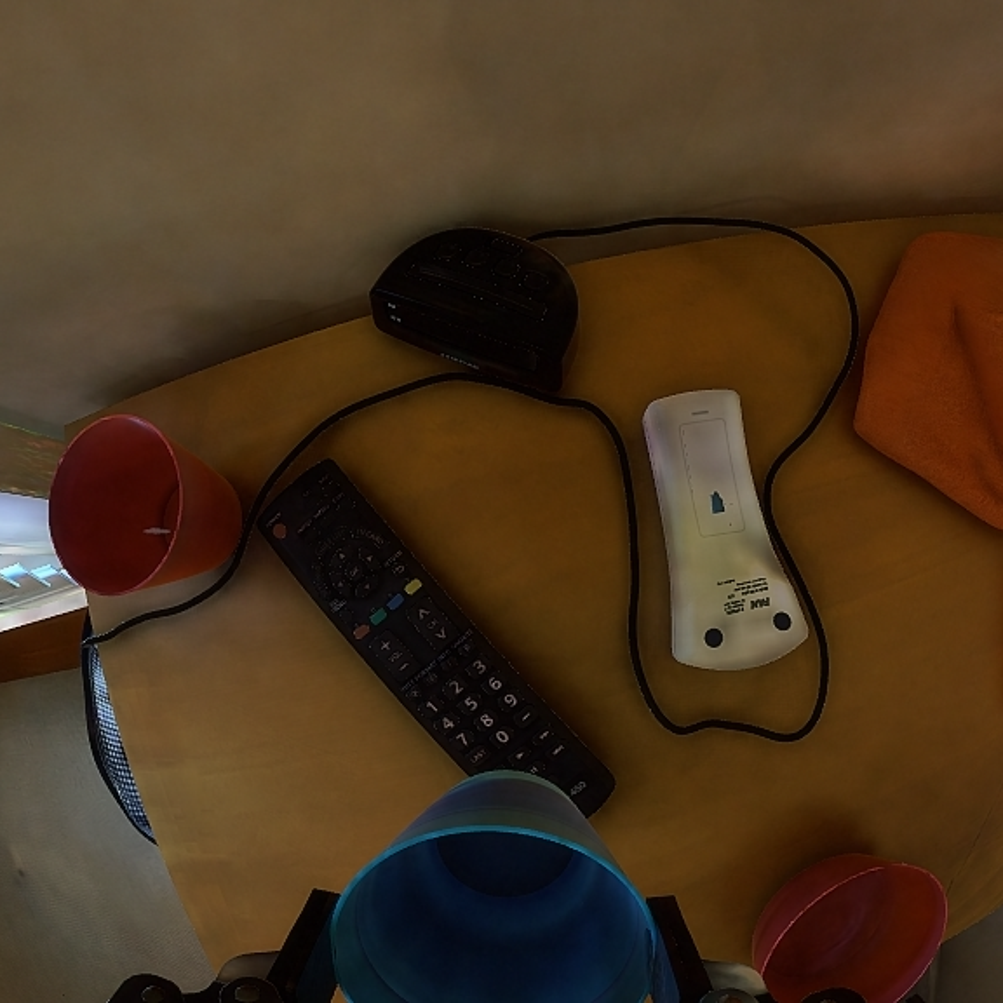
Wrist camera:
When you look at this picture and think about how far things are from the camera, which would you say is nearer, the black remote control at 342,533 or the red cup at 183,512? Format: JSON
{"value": "red cup"}
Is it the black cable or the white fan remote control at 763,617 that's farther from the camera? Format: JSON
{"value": "black cable"}
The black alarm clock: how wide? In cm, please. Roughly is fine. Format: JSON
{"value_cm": 7}
